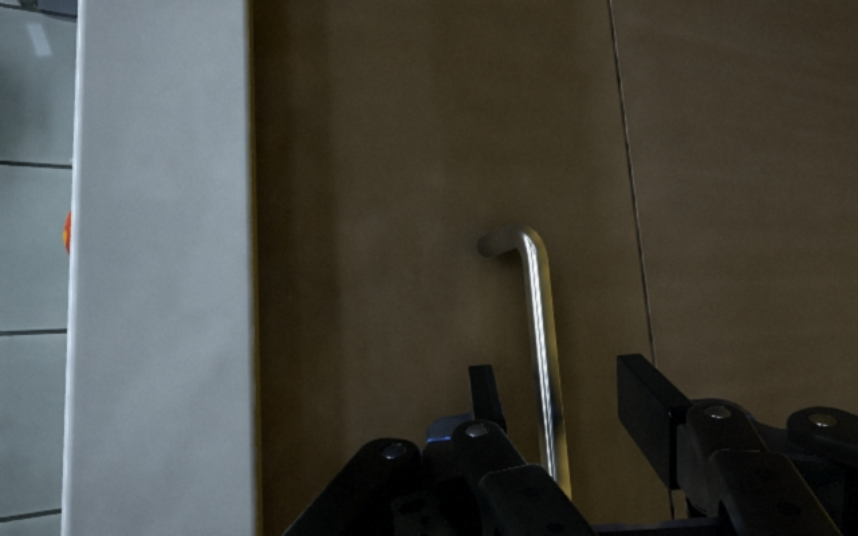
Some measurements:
sideways offset the point at x=264, y=177 vs gripper
Left 8.9 centimeters.
The point at x=847, y=257 is the target. How far do I shift sideways and vertically to align?
Right 18.4 centimeters, up 1.6 centimeters.
Teleop question: on the wrist feed, do I drive up or down to aim at the point at x=703, y=249?
Up.
Please report the left/right offset of the point at x=703, y=249 from the gripper.
Right 8.5 centimeters.
How far ahead of the fingertips, along the gripper's axis, is the point at x=847, y=257?
13.3 centimeters.
